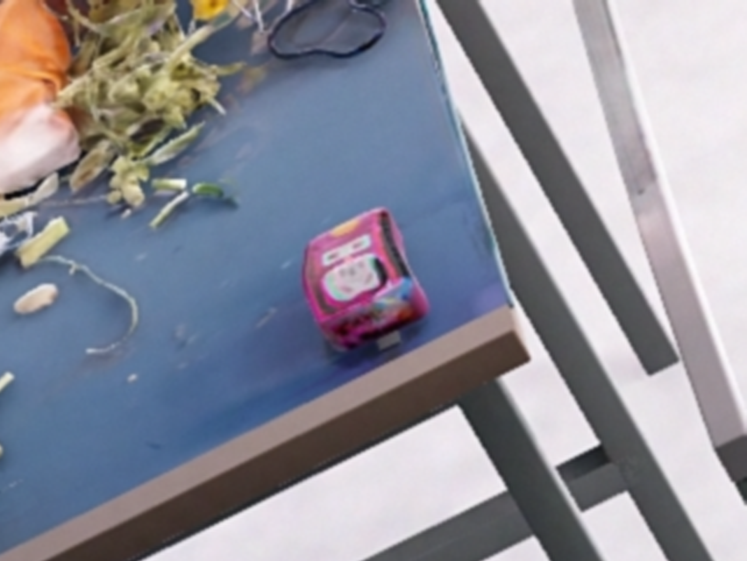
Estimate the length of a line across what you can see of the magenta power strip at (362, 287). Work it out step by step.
Actual span ≈ 6.8 cm
Edges: (311, 311), (409, 266)
Span in pixels = √((409 - 311)² + (311 - 266)²) = 108 px
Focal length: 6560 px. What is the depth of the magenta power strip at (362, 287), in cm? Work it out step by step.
Depth = focal length × actual span / span in pixels = 6560 × 6.8 / 108 = 413.0 cm
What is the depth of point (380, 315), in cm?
415.9
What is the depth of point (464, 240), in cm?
420.9
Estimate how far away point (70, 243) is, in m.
4.449
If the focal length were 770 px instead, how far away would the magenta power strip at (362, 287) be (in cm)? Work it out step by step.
Depth = focal length × actual span / span in pixels = 770 × 6.8 / 108 = 48.5 cm
